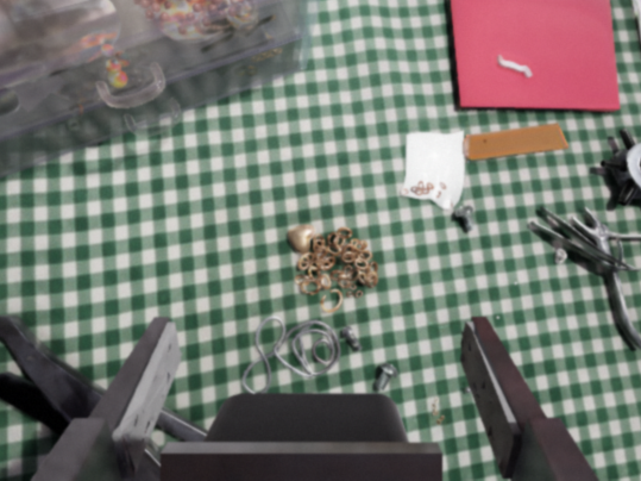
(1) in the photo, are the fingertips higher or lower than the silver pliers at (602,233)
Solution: Lower.
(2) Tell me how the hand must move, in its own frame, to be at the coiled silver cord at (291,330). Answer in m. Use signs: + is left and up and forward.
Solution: [0.019, -0.087, 0.108]
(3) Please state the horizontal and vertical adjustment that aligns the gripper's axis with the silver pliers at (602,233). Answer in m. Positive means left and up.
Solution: [-0.185, -0.051]
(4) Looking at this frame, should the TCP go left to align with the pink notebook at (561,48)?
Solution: No.
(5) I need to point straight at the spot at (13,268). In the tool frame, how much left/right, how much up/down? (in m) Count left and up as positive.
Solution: [0.176, -0.046]
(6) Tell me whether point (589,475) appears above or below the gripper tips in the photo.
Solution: Below.
